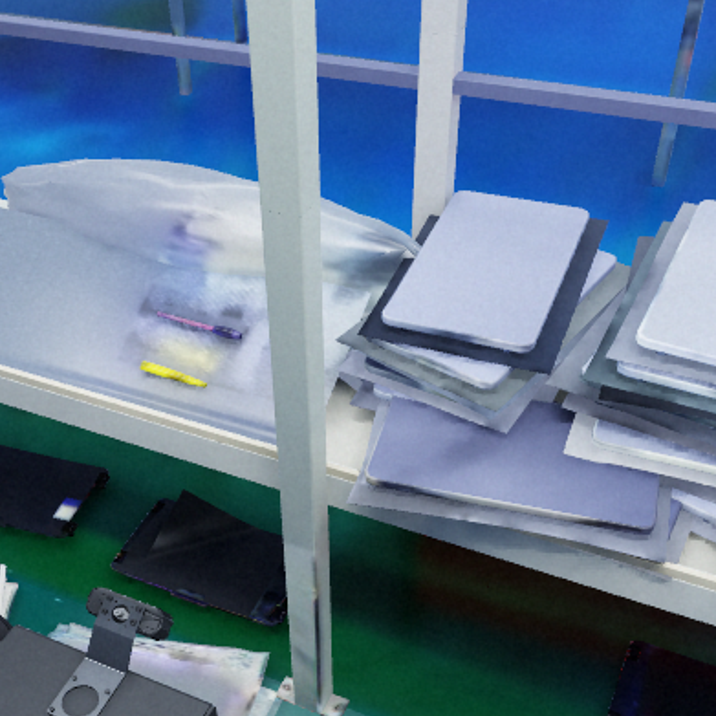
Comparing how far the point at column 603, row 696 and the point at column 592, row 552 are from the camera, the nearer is the point at column 592, row 552.
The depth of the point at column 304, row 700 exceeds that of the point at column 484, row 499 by 37 cm.
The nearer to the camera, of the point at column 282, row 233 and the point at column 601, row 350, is the point at column 282, row 233.
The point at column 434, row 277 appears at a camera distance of 143 cm.
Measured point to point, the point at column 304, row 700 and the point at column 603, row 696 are 47 cm apart.
